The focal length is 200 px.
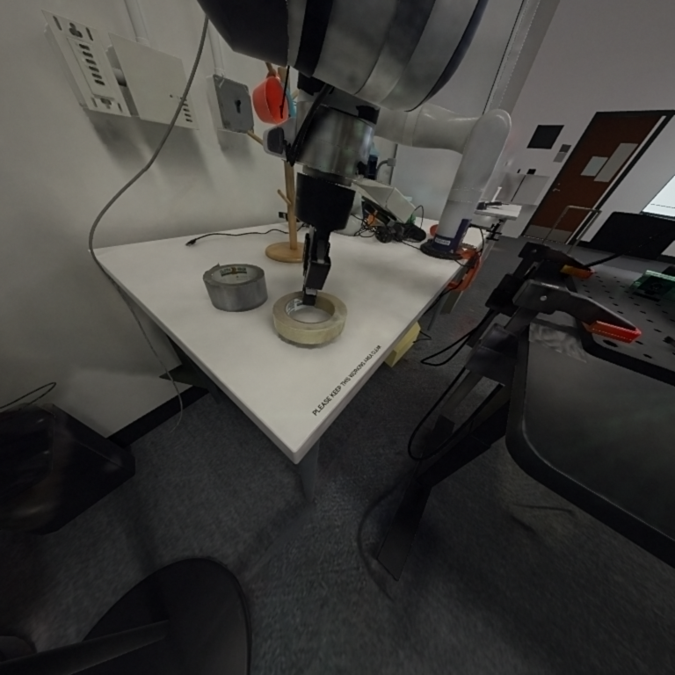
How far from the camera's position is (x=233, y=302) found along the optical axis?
34.2 cm

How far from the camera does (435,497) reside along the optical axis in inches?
30.53

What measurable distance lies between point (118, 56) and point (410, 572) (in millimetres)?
1473

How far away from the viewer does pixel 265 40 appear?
0.375 feet

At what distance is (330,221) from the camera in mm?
250

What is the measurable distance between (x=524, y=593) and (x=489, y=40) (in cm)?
213.8

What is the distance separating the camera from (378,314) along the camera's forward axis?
0.387 meters

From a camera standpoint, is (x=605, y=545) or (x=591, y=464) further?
(x=605, y=545)

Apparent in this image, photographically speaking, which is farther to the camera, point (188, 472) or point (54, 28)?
point (188, 472)

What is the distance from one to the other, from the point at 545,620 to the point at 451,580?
25.7cm

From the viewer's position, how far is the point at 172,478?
757 millimetres

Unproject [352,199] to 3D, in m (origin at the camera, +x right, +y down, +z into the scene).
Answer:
(0.020, -0.175, 0.255)

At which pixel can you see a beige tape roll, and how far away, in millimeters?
(319, 333), 277 millimeters

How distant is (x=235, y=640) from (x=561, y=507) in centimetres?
116.9

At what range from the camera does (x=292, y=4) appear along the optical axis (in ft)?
0.334

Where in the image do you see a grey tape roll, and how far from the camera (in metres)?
(247, 288), 0.338 metres

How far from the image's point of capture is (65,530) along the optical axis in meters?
0.635

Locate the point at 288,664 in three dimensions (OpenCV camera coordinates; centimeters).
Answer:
(-12.1, 80.9, 49.4)

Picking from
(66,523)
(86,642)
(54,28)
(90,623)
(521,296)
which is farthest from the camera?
(66,523)
